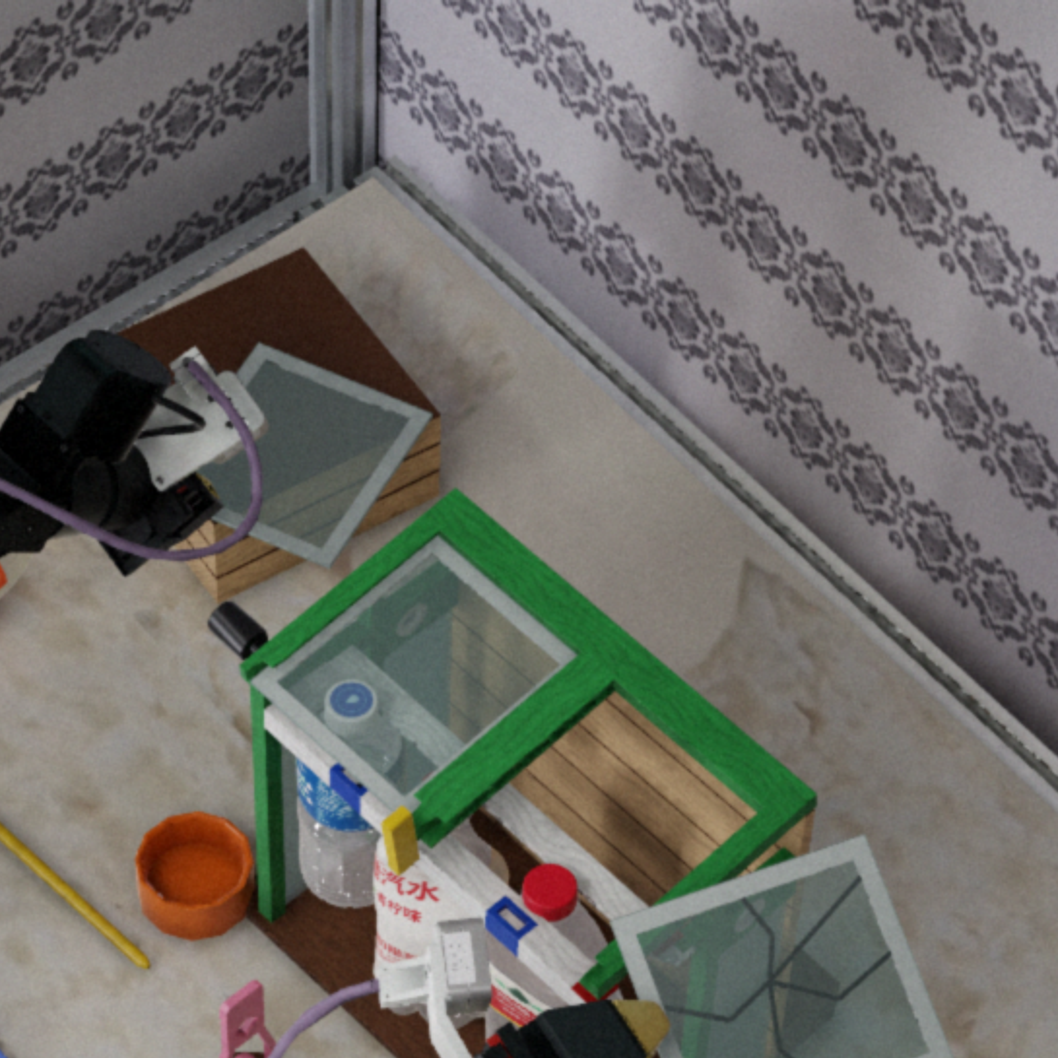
Measured across, the pane seen at (400, 695) comes to fourteen centimetres.
The real-world distance between the pane seen at (400, 695) and the cracked pane seen at (812, 971) is approximately thirty-three centimetres.
